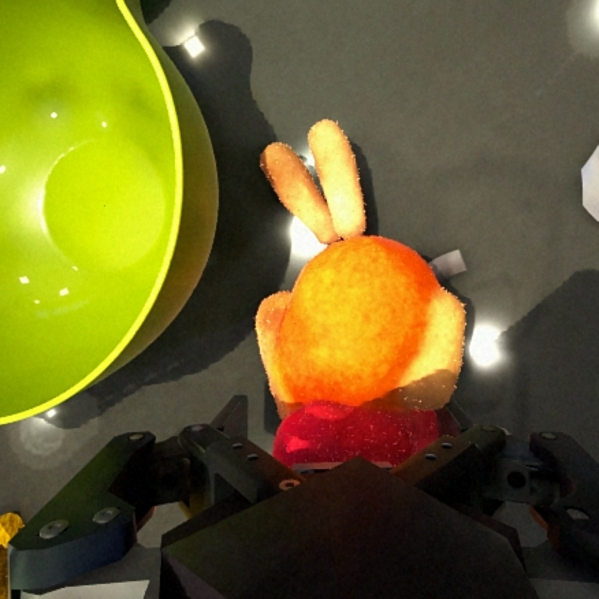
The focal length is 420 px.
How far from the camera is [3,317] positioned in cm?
24.4

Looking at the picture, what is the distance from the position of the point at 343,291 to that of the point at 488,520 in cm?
8.7

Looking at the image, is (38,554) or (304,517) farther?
(38,554)

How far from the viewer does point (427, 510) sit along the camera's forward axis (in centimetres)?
6.6

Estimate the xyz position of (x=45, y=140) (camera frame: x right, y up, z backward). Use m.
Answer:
(-0.143, 0.093, -0.249)

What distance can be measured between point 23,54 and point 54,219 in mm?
87

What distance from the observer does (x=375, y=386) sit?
0.164 m

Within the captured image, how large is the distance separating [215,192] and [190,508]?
0.388 feet

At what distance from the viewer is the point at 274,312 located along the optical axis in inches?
7.79

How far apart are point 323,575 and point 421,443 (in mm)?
134

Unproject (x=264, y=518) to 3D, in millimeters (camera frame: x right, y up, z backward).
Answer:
(-5, -34, -69)

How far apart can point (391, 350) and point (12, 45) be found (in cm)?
23.8

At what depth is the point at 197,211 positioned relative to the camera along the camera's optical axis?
0.527ft

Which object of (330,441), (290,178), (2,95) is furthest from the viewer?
(2,95)

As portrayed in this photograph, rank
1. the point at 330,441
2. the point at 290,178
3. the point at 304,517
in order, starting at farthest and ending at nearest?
the point at 290,178 → the point at 330,441 → the point at 304,517

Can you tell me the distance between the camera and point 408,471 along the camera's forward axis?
10.7cm

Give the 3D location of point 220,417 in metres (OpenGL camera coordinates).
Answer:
(-0.028, -0.044, -0.168)

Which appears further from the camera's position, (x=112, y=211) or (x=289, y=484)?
(x=112, y=211)

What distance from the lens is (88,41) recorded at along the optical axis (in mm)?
208

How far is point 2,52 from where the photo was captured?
0.217 metres

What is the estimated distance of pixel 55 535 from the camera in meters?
0.098

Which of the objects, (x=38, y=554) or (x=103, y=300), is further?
(x=103, y=300)

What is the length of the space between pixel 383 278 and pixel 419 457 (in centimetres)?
6.8
